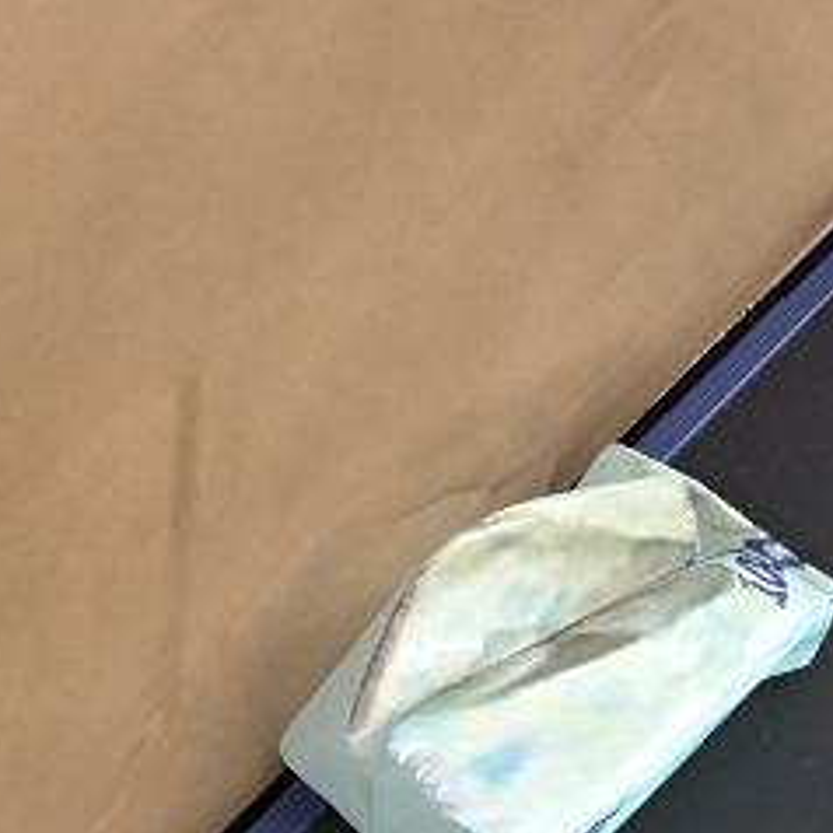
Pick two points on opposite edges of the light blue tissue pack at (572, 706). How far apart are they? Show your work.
Real span ≈ 7.0 cm
Opposite edges: (427, 556), (653, 790)
Apparent span = √((653 − 427)² + (790 − 556)²) = 325 px
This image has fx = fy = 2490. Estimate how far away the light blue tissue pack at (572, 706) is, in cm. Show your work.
Distance from the camera = focal length × real span / apparent span = 2490 × 7.0 / 325 = 53.6 cm
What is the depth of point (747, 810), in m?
0.58
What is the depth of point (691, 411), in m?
0.65
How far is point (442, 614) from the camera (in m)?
0.53
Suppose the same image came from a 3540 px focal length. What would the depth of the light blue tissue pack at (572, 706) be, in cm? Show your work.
Distance from the camera = focal length × real span / apparent span = 3540 × 7.0 / 325 = 76.2 cm
